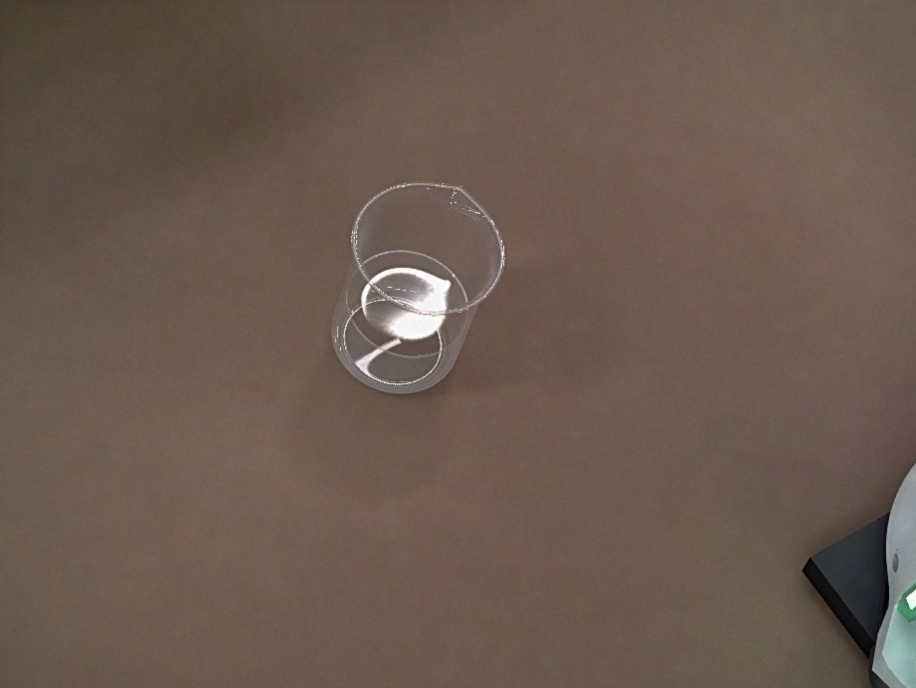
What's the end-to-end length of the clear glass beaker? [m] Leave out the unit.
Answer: 0.09
